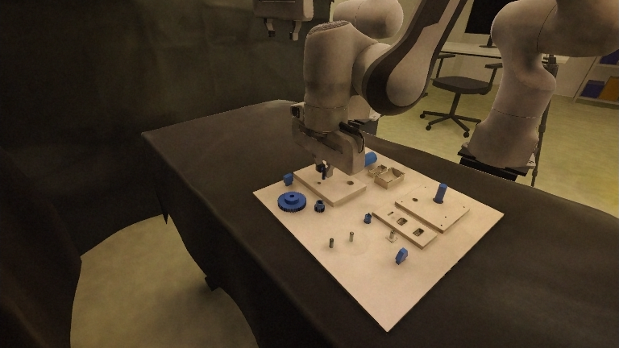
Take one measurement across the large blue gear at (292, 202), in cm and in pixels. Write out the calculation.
True size ~ 6.2 cm
Edges: (277, 202), (306, 202)
Size in pixels = 306 - 277 = 29 px
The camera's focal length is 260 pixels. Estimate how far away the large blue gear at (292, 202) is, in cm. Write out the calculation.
Depth = focal length * true size / size in pixels = 260 * 6.2 / 29 = 55.6 cm
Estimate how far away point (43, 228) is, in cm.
105.7
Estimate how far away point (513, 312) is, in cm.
37.2
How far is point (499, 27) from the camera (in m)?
0.63
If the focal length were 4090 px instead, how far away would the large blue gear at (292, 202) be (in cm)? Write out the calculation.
Depth = focal length * true size / size in pixels = 4090 * 6.2 / 29 = 874.4 cm
